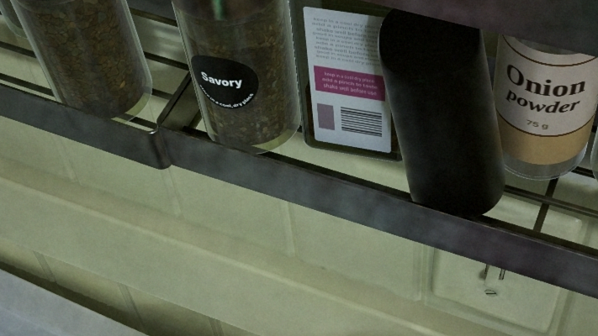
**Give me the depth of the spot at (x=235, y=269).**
around 62 cm

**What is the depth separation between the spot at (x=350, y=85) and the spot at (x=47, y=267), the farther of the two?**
around 47 cm

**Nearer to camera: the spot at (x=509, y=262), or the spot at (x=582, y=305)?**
the spot at (x=509, y=262)

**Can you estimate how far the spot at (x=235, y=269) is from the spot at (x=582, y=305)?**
around 22 cm

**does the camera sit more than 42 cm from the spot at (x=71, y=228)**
yep

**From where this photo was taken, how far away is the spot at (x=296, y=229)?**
around 58 cm

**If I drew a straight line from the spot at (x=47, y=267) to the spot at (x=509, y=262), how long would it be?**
around 55 cm

